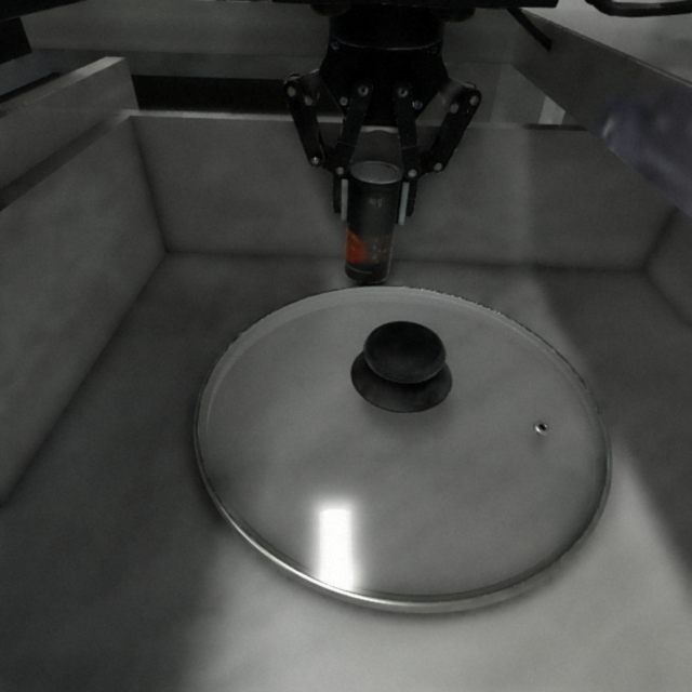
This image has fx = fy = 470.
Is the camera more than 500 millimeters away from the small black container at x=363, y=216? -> no
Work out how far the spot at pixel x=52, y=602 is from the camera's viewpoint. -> It's about 209 millimeters away.
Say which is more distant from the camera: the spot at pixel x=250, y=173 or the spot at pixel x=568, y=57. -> That would be the spot at pixel x=250, y=173.
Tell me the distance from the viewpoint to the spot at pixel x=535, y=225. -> 412 millimeters, roughly.
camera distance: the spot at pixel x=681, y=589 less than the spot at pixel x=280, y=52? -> yes
